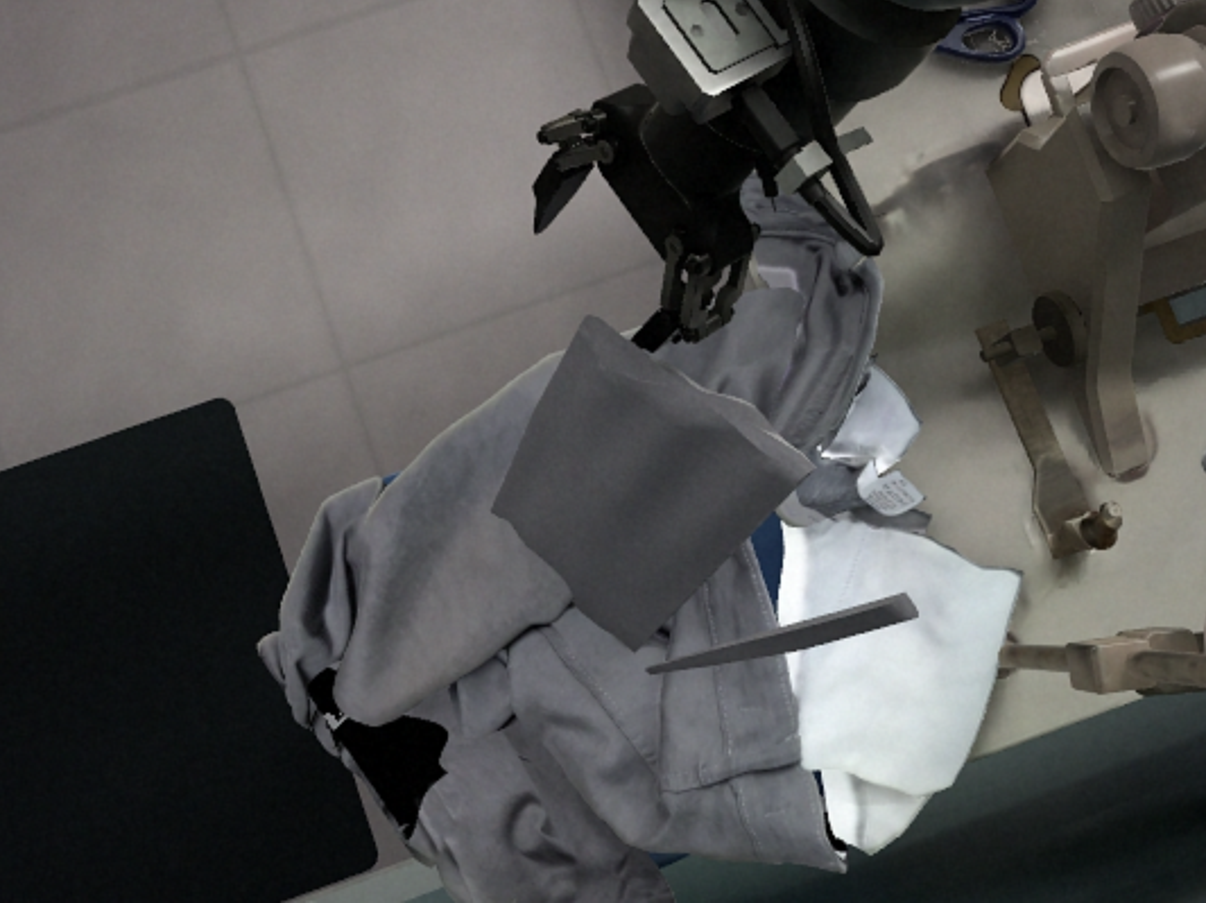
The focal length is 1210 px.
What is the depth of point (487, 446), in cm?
75.0
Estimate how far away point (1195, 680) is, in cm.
53.7
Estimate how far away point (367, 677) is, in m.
0.752
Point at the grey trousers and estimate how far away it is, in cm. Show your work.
Pixel: (526, 591)
Edge pixels: (396, 833), (920, 431)
Span in the image = √((920 − 396)² + (833 − 431)²) = 660 px
Physical span ≈ 40.1 cm
Depth = focal length × physical span ÷ span in the image = 1210 × 40.1 ÷ 660 = 73.5 cm
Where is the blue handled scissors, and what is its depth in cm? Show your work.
Pixel: (965, 26)
Edge pixels: (985, 9), (985, 65)
Span in the image = 65 − 9 = 56 px
Physical span ≈ 3.9 cm
Depth = focal length × physical span ÷ span in the image = 1210 × 3.9 ÷ 56 = 84.3 cm
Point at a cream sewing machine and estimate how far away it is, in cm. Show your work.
Pixel: (1179, 114)
Edge pixels: (1150, 34), (1186, 158)
Span in the image = √((1186 − 1150)² + (158 − 34)²) = 129 px
Physical span ≈ 6.6 cm
Depth = focal length × physical span ÷ span in the image = 1210 × 6.6 ÷ 129 = 61.9 cm
